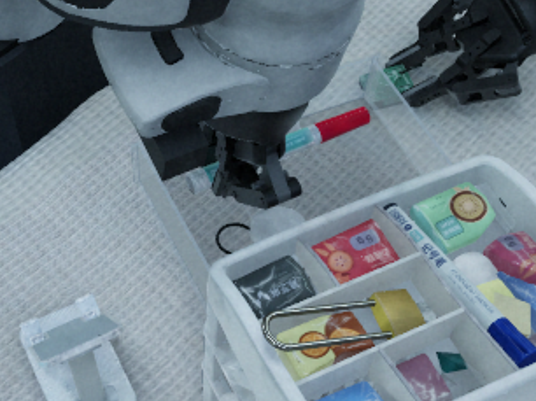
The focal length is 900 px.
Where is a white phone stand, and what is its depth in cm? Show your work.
Position in the image: (79, 379)
Opposite edges: (39, 383), (113, 351)
Size in pixels = √((113 − 39)² + (383 − 351)²) = 81 px
Real size ≈ 6.6 cm
Distance from the camera = focal length × real size ÷ size in pixels = 900 × 6.6 ÷ 81 = 73.3 cm
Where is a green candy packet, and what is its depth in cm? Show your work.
Position in the image: (473, 214)
Opposite edges: (450, 189), (473, 243)
Size in pixels = √((473 − 450)² + (243 − 189)²) = 59 px
Real size ≈ 4.0 cm
Distance from the camera = focal length × real size ÷ size in pixels = 900 × 4.0 ÷ 59 = 61.0 cm
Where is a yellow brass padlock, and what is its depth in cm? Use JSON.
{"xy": [402, 317], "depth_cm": 54.8}
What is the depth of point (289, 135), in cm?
65.4
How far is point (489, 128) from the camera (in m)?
0.884
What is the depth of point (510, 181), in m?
0.585
